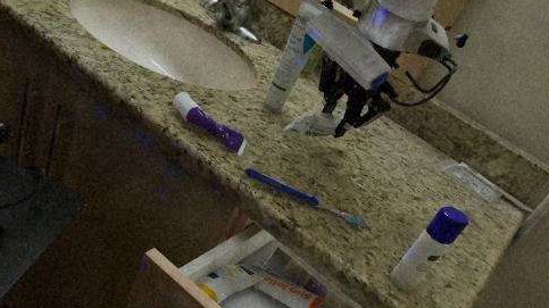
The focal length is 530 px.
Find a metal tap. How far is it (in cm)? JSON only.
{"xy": [235, 10], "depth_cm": 118.3}
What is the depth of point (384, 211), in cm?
82.2
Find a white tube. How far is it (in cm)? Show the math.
Pixel: (218, 282)
Edges: (224, 264), (238, 290)
Apparent size = √((238 − 224)² + (290 − 264)²) = 30 px
True size ≈ 4.1 cm
Distance = focal length × true size / apparent size = 530 × 4.1 / 30 = 72.4 cm
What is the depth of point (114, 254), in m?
1.014
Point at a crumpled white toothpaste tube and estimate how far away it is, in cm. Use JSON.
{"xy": [314, 119], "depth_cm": 83.8}
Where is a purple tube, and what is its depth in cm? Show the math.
Pixel: (232, 140)
Edges: (188, 110), (244, 147)
Apparent size = √((244 − 188)² + (147 − 110)²) = 67 px
True size ≈ 10.3 cm
Distance = focal length × true size / apparent size = 530 × 10.3 / 67 = 81.5 cm
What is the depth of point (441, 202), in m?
0.913
